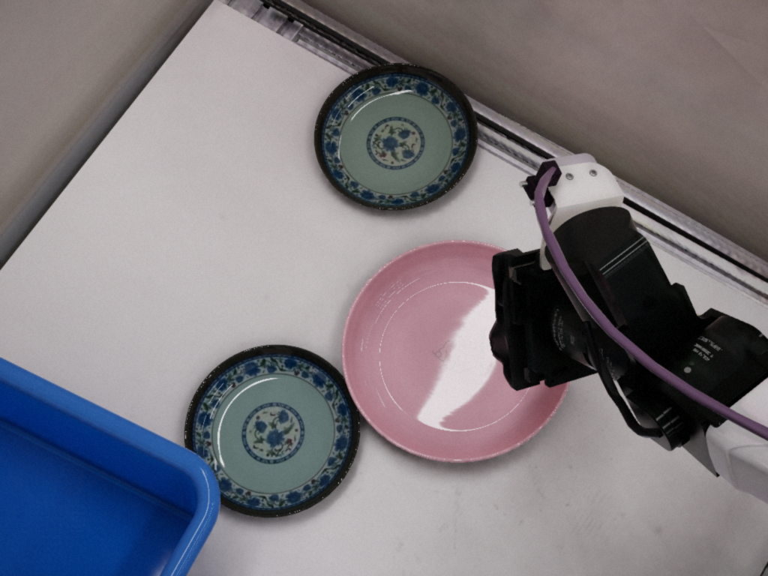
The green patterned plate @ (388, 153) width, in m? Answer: ~0.15 meters
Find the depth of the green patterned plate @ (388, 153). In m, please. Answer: ~1.21 meters
